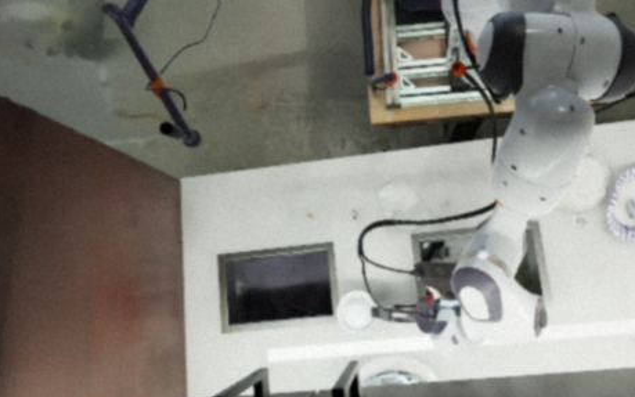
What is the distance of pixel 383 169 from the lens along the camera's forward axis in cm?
125.8

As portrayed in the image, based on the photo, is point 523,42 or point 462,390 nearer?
point 462,390

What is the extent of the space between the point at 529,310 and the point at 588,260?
0.38 metres

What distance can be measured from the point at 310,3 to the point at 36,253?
5.997ft

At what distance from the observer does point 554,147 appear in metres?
0.67

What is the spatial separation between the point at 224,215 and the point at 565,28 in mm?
881

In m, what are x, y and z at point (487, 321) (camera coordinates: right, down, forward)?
(0.289, 0.209, 0.891)

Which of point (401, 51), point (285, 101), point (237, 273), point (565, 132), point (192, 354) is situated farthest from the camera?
point (285, 101)

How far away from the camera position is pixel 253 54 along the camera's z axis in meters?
2.30

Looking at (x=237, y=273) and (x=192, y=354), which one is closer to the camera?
(x=192, y=354)

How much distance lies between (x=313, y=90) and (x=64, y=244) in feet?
5.02

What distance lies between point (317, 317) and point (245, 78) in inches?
53.97

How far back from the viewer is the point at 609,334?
1125 mm

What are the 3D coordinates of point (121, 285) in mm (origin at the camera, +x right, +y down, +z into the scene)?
(-372, 164, 1006)

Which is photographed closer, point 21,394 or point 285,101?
point 21,394

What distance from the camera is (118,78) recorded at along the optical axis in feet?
7.83

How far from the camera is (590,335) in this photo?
1131 mm

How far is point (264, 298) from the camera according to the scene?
162.2cm

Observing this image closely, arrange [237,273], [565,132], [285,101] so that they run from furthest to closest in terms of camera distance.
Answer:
[285,101], [237,273], [565,132]

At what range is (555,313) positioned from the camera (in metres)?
1.15

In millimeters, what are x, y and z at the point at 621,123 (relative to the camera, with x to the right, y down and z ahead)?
(703, -173, 1187)

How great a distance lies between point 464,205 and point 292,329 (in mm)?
494

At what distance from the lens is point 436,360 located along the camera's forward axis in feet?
3.85
